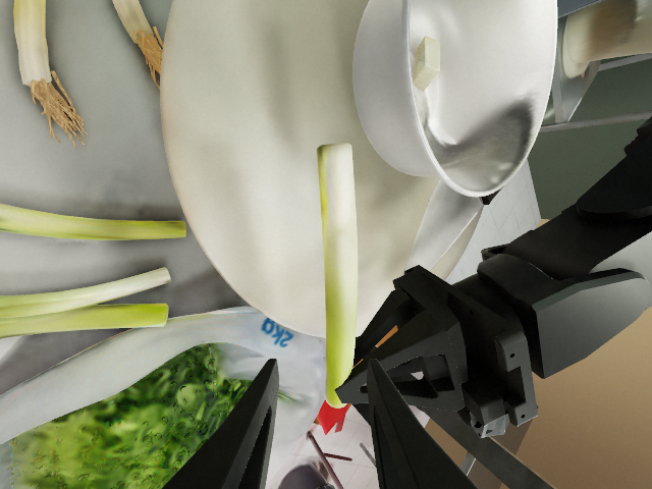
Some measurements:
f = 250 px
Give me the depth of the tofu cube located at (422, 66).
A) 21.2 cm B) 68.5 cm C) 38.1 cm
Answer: A
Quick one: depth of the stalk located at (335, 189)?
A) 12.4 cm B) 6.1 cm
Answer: A
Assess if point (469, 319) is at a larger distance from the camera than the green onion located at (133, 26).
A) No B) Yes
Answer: A
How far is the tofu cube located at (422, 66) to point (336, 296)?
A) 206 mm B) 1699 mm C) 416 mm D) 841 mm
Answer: A
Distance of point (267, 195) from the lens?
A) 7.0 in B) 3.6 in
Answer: A
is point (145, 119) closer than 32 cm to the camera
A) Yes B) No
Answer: A
